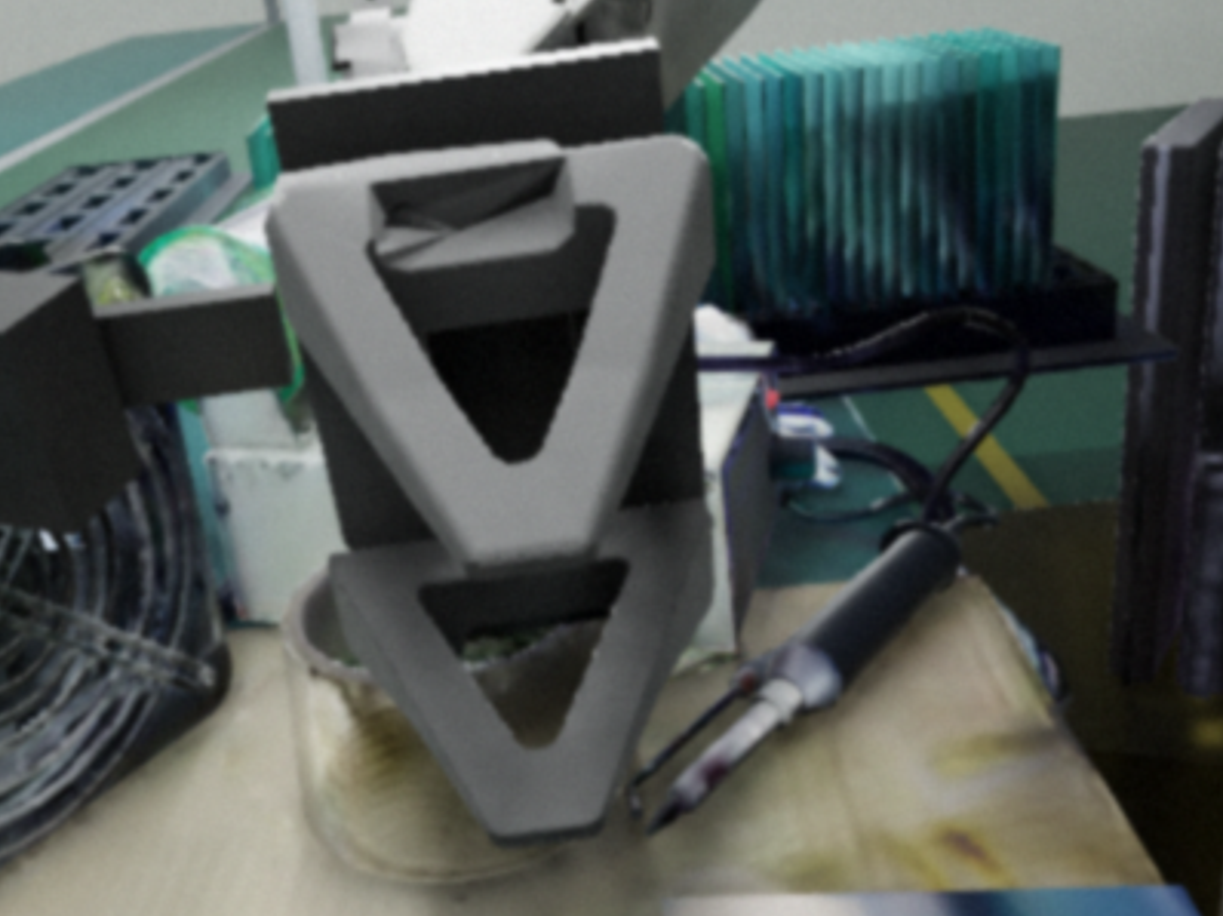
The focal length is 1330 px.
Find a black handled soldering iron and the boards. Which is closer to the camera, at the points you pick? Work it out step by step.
Black handled soldering iron: pixel (821, 674), depth ≈ 40.2 cm
Boards: pixel (969, 149), depth ≈ 64.7 cm
Depths: 40.2 < 64.7
Closer: black handled soldering iron
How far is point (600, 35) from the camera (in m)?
0.398
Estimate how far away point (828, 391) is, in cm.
65.6
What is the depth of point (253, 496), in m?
0.476
